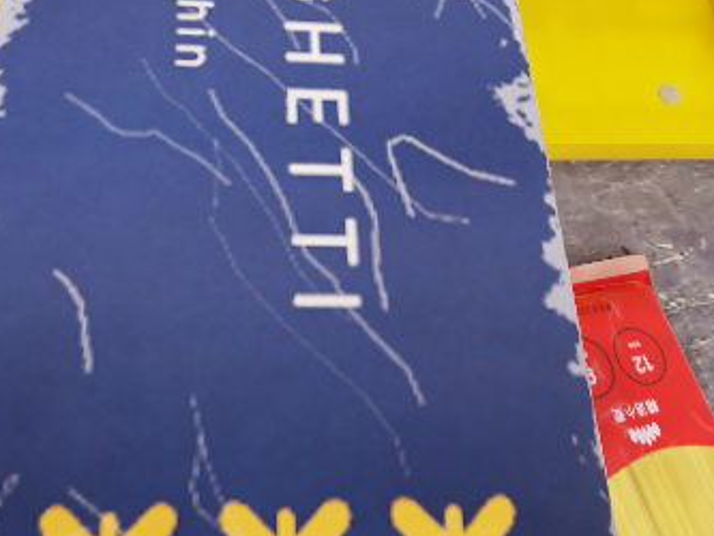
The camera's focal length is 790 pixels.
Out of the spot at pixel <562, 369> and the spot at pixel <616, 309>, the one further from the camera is the spot at pixel <616, 309>.
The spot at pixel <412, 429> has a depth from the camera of 81 millimeters.
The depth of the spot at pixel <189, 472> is 75 millimeters.
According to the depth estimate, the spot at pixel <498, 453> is 82 millimeters from the camera.
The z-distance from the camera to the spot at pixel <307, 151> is 91 millimeters.
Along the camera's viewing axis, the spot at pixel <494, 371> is 85 millimeters out.
